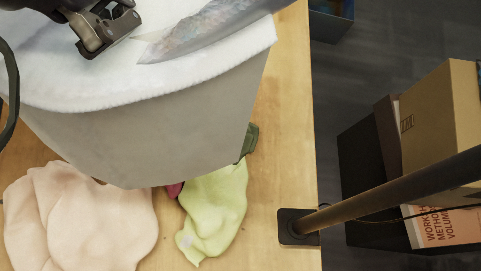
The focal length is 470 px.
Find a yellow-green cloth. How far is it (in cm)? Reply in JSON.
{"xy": [215, 230], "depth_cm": 80.0}
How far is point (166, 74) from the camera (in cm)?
35.1
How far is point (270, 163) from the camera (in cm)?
92.2
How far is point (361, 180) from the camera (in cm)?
174.6
